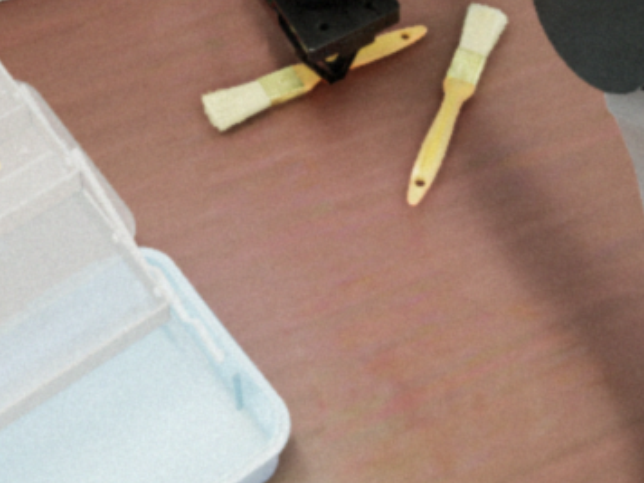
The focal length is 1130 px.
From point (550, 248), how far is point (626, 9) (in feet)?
1.221

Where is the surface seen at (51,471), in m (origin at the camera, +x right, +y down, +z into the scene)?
(-0.158, 0.134, 0.655)

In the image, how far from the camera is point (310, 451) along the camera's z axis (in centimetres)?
66.5

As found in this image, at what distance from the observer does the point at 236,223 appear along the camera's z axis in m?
0.737

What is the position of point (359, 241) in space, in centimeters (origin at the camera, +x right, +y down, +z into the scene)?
(2.4, 0.0, 73.2)

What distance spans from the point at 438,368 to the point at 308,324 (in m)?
0.086

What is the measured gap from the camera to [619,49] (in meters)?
0.386

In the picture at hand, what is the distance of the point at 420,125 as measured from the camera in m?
0.775

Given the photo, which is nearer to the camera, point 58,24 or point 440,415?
point 440,415

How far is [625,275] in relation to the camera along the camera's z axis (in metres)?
0.723

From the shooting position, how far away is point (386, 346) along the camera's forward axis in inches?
27.46

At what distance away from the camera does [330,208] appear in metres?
0.743

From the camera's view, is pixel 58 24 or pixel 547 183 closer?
pixel 547 183

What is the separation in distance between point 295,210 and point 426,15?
18.7 cm

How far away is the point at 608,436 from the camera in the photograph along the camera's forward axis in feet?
2.204

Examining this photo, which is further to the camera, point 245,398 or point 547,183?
point 547,183

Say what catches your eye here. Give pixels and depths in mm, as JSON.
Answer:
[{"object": "yellow paintbrush", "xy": [301, 78], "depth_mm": 777}]

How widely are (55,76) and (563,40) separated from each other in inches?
18.41
